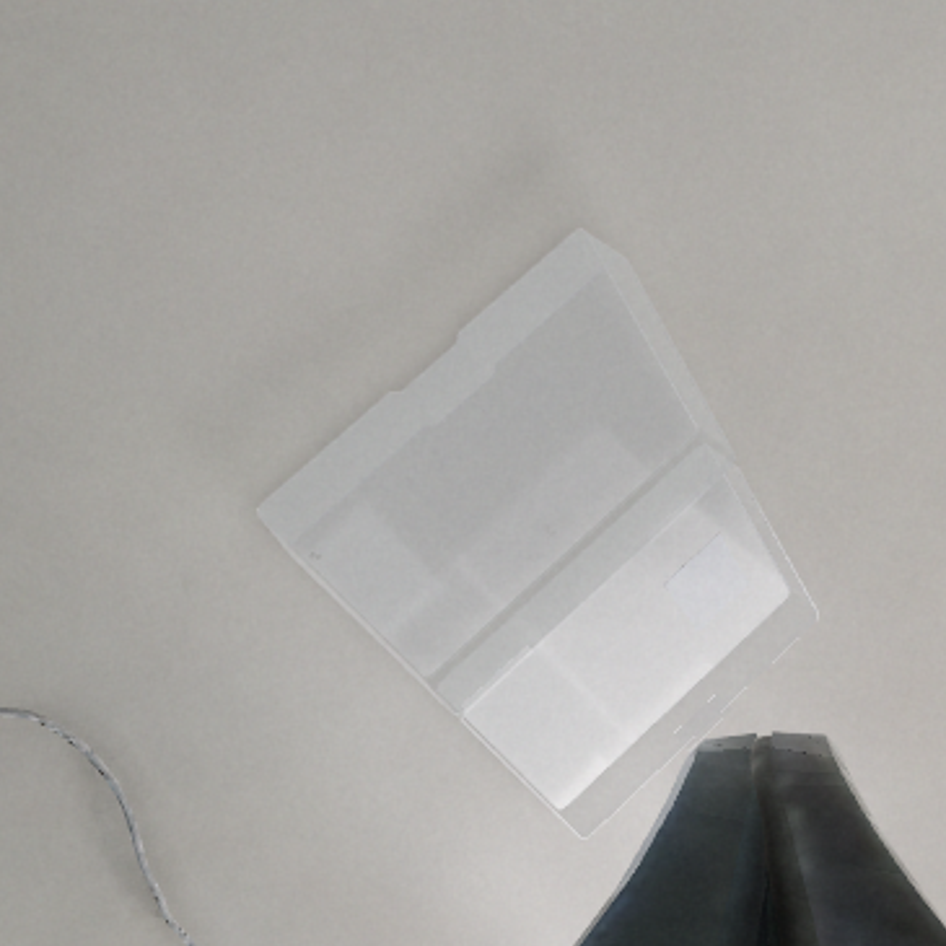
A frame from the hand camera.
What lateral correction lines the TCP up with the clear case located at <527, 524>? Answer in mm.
left: 61
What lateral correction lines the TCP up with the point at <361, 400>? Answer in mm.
left: 94
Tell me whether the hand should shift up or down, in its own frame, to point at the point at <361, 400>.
down
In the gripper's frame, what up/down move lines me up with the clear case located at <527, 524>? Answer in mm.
down: 104
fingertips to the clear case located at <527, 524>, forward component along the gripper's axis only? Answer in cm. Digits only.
29.4
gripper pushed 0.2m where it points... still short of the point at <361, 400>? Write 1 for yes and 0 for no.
1
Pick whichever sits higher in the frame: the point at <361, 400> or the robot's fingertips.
the point at <361, 400>
